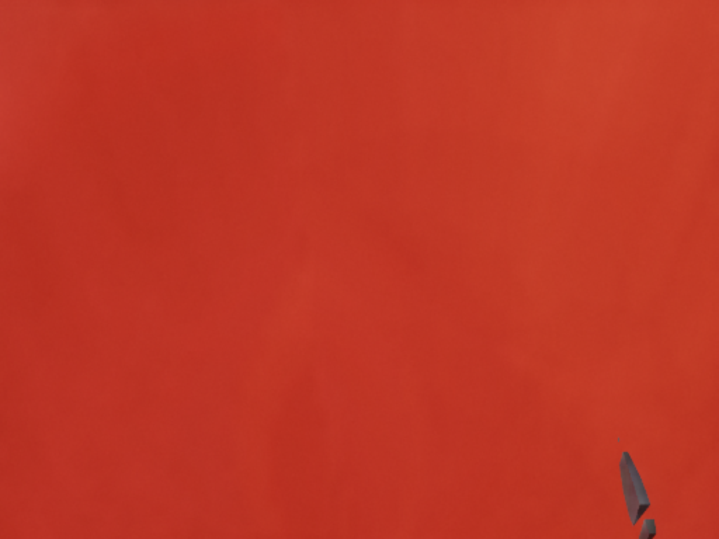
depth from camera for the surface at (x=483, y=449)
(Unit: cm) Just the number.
12.8

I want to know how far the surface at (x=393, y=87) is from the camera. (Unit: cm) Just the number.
10.4

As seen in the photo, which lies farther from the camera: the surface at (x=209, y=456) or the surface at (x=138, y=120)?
surface at (x=209, y=456)

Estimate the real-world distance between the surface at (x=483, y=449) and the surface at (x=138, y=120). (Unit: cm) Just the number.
7.0

